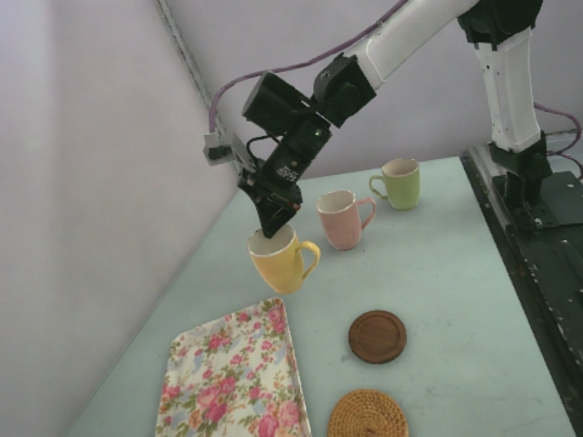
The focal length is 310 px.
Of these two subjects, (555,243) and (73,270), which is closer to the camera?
(555,243)

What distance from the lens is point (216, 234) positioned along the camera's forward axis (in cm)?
88.8

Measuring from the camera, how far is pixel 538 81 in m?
0.707

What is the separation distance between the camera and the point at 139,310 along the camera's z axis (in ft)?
2.243

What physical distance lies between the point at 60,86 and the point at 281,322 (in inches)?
22.29

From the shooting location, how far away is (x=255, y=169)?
1.515ft

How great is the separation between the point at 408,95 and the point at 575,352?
0.683 meters

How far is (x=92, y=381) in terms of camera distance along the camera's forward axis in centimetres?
58.4

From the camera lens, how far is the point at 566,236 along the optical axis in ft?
1.616

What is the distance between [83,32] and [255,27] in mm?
374

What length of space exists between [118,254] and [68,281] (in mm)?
100

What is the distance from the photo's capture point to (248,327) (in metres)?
0.576

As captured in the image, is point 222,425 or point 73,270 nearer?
point 222,425

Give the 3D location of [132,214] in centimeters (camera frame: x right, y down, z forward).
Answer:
(-32.9, -0.9, 69.6)

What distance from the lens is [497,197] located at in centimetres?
63.1

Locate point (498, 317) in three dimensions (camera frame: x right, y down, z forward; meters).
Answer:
(0.313, 0.149, 0.428)

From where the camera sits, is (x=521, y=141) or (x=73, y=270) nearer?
(x=521, y=141)

